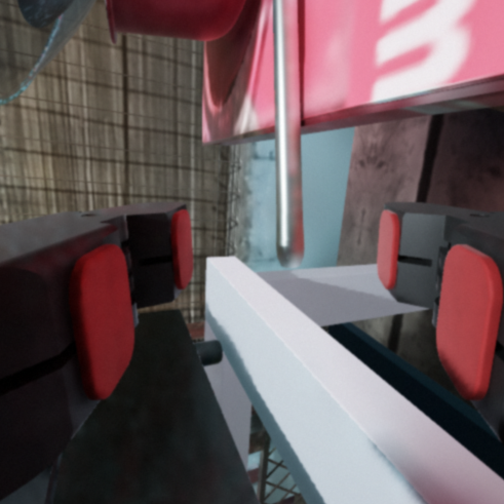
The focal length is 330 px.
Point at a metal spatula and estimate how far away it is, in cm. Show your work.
Position in the image: (289, 140)
Endpoints: (274, 95), (299, 94)
Size in pixels = √((299 − 274)² + (95 − 94)²) = 25 px
Physical size ≈ 1.2 cm
Distance from the camera = focal length × physical size ÷ size in pixels = 330 × 1.2 ÷ 25 = 15.8 cm
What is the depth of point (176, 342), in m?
0.279
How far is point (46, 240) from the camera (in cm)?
7.1
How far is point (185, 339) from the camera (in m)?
0.285
